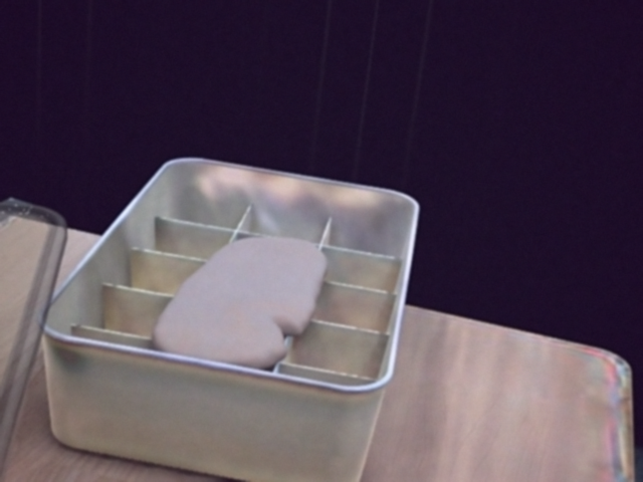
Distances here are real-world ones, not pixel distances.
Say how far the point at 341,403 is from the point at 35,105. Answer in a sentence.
The real-world distance between the point at 341,403 and the point at 35,105 is approximately 180.2 centimeters.

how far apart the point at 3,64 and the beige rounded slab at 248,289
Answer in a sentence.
The beige rounded slab at 248,289 lies at a distance from the point at 3,64 of about 164.8 centimeters.

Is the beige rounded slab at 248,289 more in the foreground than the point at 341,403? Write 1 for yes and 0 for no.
0

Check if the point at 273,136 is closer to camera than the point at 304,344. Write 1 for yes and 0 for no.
0

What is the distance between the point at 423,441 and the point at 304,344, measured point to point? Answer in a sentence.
distance from the point at 423,441 to the point at 304,344 is roughly 9.6 centimeters

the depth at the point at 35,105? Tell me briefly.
The depth of the point at 35,105 is 219.8 centimeters.

